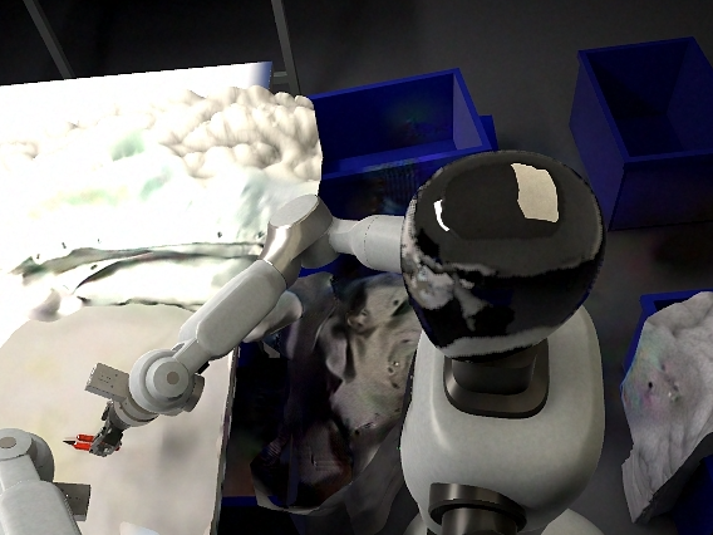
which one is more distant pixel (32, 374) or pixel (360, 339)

Pixel (360, 339), by depth.

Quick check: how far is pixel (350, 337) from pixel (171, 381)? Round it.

My estimate is 0.9 m.

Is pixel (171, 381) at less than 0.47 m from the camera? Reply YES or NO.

NO

